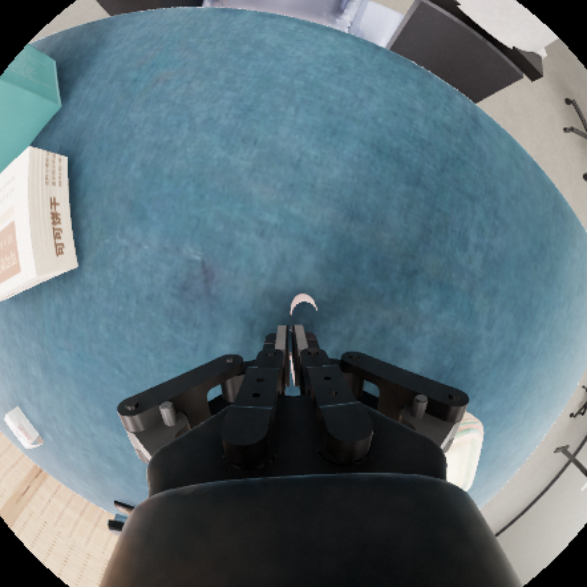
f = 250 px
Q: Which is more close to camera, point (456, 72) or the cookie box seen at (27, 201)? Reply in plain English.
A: The cookie box seen at (27, 201) sits closer.
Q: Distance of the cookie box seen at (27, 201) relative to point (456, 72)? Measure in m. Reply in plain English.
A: My estimate is 0.450 m.
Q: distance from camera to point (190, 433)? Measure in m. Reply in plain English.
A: Close to 0.062 m.
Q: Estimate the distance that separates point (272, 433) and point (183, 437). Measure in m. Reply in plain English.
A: Just about 0.026 m.
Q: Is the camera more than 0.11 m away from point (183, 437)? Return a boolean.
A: false
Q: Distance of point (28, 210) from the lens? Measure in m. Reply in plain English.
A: 0.098 m.
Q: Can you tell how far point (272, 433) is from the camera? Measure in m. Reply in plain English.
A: Depth: 0.065 m.
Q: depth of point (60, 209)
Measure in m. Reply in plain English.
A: Maybe 0.132 m.
